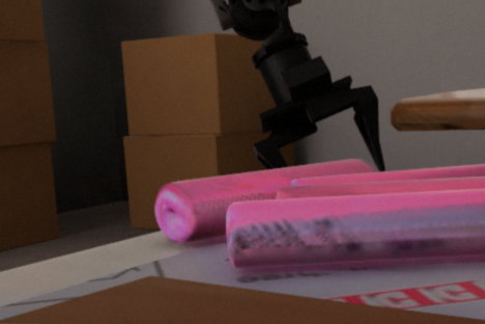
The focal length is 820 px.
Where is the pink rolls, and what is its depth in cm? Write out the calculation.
Position in the image: (283, 236)
Opposite edges: (389, 193), (393, 260)
Span in pixels = √((393 - 389)² + (260 - 193)²) = 67 px
True span ≈ 2.5 cm
Depth = focal length × true span / span in pixels = 820 × 2.5 / 67 = 30.6 cm
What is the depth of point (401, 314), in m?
0.223
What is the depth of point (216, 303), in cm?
24.3
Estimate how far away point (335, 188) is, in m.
0.345
